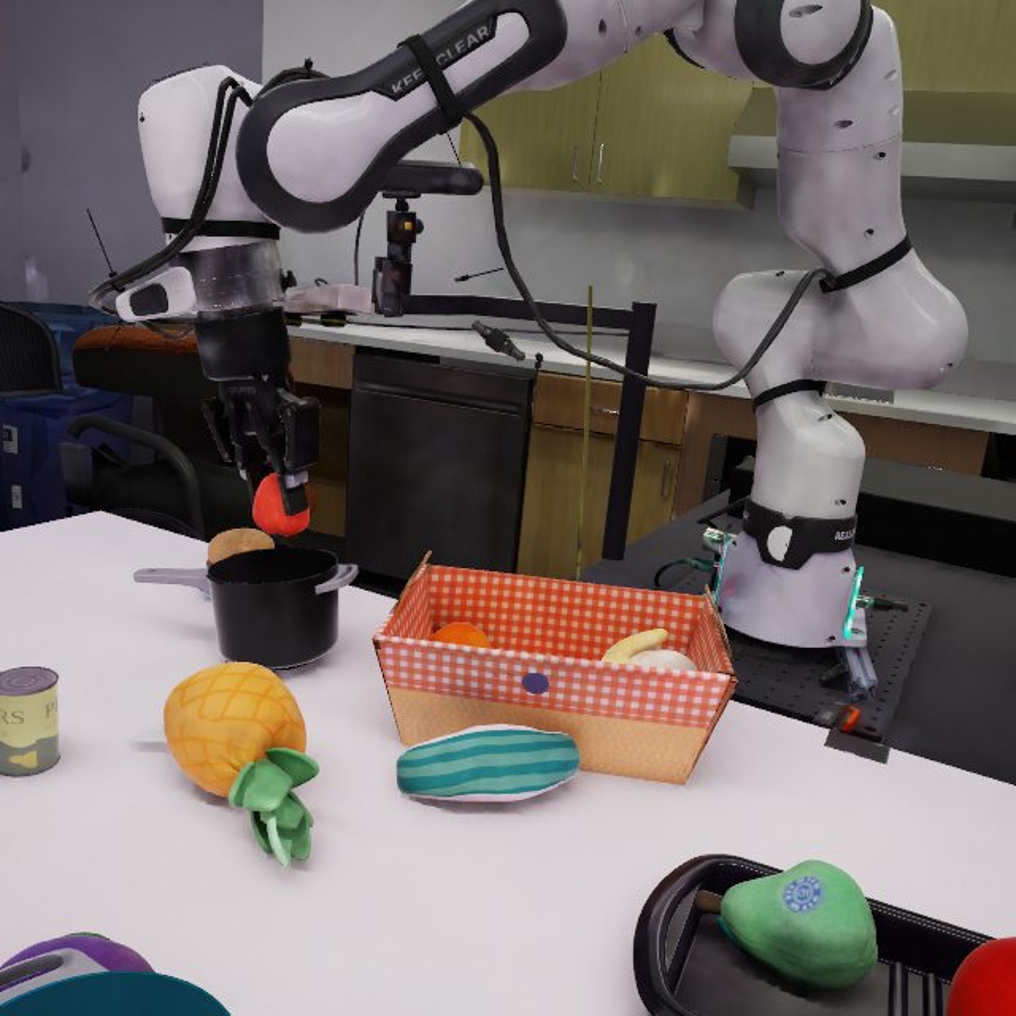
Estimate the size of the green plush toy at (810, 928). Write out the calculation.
True span ≈ 7.5 cm
Edge pixels: (738, 950), (871, 911)
Span in pixels = √((871 − 738)² + (950 − 911)²) = 139 px
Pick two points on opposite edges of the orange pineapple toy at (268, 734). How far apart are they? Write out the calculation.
True span ≈ 7.7 cm
Edge pixels: (220, 795), (295, 700)
Span in pixels = √((295 − 220)² + (795 − 700)²) = 121 px
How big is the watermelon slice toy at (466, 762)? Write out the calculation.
True span ≈ 13.0 cm
Edge pixels: (396, 762), (579, 762)
Span in pixels = 579 − 396 = 183 px
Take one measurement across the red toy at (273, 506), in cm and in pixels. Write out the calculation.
True span ≈ 5.0 cm
Edge pixels: (257, 490), (298, 531)
Span in pixels = √((298 − 257)² + (531 − 490)²) = 58 px
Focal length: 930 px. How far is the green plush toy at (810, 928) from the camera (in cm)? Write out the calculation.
Depth = focal length × true span / span in pixels = 930 × 7.5 / 139 = 50.2 cm
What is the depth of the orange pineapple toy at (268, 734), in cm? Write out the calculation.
Depth = focal length × true span / span in pixels = 930 × 7.7 / 121 = 59.2 cm
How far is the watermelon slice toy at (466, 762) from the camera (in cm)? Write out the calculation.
Depth = focal length × true span / span in pixels = 930 × 13.0 / 183 = 66.1 cm
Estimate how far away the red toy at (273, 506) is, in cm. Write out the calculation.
Depth = focal length × true span / span in pixels = 930 × 5.0 / 58 = 80.2 cm
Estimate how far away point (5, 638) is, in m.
0.84
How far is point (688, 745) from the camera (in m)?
0.68
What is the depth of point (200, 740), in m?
0.60
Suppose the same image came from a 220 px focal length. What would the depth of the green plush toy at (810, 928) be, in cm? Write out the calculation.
Depth = focal length × true span / span in pixels = 220 × 7.5 / 139 = 11.9 cm
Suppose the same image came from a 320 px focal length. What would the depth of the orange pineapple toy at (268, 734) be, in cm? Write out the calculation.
Depth = focal length × true span / span in pixels = 320 × 7.7 / 121 = 20.4 cm
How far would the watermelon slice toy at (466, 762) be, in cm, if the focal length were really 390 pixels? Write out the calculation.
Depth = focal length × true span / span in pixels = 390 × 13.0 / 183 = 27.7 cm
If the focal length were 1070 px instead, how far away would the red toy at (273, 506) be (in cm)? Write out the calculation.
Depth = focal length × true span / span in pixels = 1070 × 5.0 / 58 = 92.2 cm
